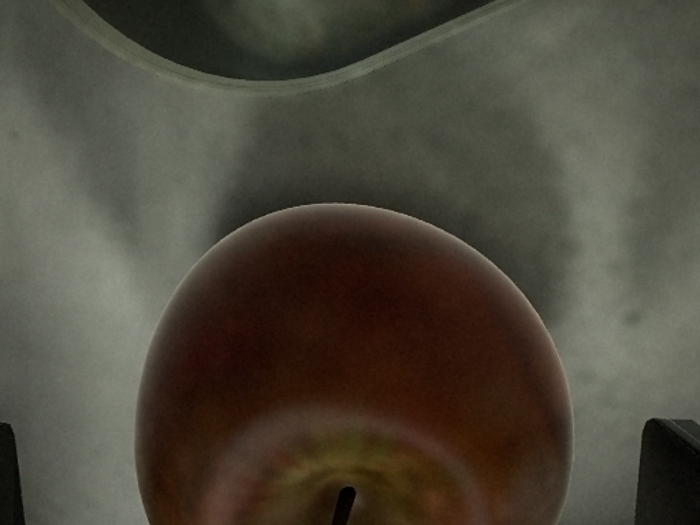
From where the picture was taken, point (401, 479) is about 8.5 cm away.
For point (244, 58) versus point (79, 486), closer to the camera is point (79, 486).
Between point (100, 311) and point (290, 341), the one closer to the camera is point (290, 341).
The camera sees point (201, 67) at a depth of 19.1 cm.
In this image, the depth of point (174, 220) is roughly 12.8 cm.
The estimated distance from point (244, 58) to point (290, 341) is 17.7 cm.
